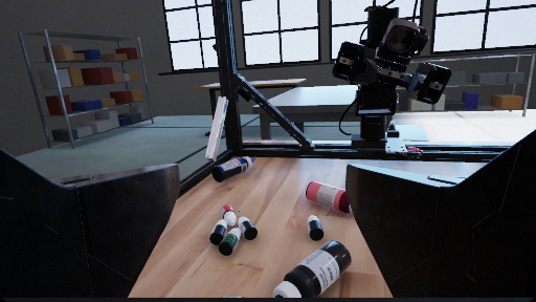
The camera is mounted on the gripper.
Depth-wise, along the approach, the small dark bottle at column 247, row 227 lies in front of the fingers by 28.3cm.
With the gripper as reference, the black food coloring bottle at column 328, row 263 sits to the right.
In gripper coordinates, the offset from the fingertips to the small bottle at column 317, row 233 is 6.8cm to the right, 16.2cm down and 26.8cm forward.
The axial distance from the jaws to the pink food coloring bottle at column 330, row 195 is 35.0cm.
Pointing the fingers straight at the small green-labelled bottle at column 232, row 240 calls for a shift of 4.3cm to the left and 16.5cm down.
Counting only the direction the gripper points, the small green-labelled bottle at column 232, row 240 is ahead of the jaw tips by 25.5cm.
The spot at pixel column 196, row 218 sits 41.5cm from the gripper's fingertips.
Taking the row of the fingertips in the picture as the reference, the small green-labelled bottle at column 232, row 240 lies below it.
